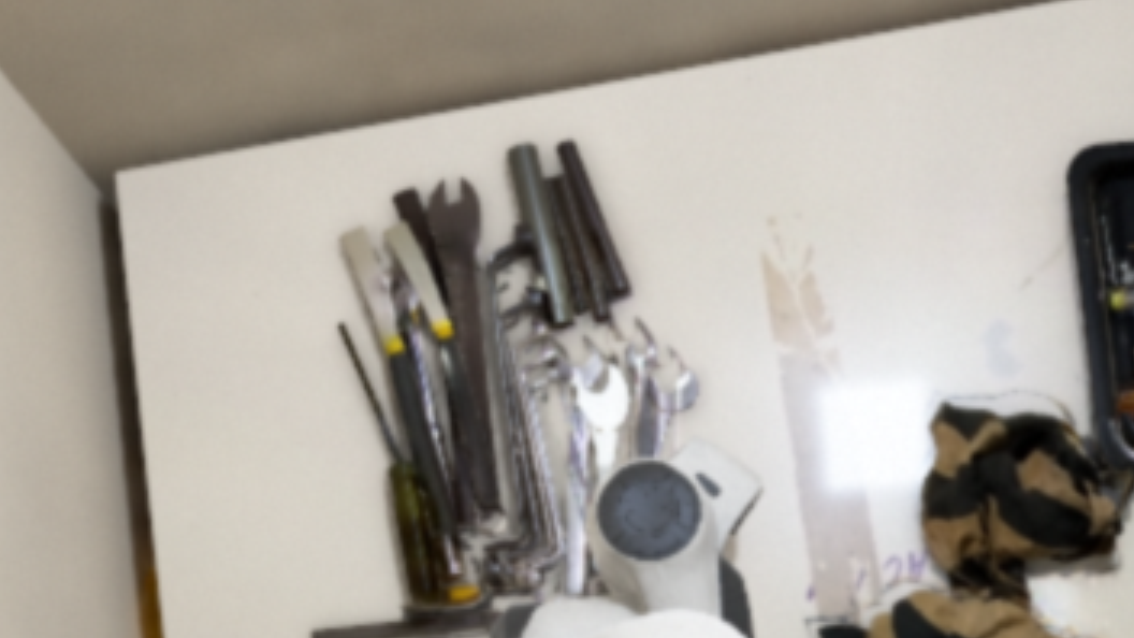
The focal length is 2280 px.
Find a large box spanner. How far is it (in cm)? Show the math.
Location: (549, 275)
Edges: (520, 145), (561, 328)
Size in the image = sqrt((561 - 520)**2 + (328 - 145)**2) = 188 px
Actual size ~ 16.3 cm
Distance from the camera = focal length * actual size / size in the image = 2280 * 16.3 / 188 = 197.7 cm
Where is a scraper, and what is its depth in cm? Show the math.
Location: (410, 249)
Edges: (399, 226), (496, 501)
Size in the image = sqrt((496 - 399)**2 + (501 - 226)**2) = 292 px
Actual size ~ 25.3 cm
Distance from the camera = focal length * actual size / size in the image = 2280 * 25.3 / 292 = 197.5 cm
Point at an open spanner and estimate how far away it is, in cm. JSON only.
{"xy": [645, 439], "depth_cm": 185.2}
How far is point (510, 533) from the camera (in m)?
1.857
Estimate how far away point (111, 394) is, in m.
1.985
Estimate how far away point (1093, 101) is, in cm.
188.4
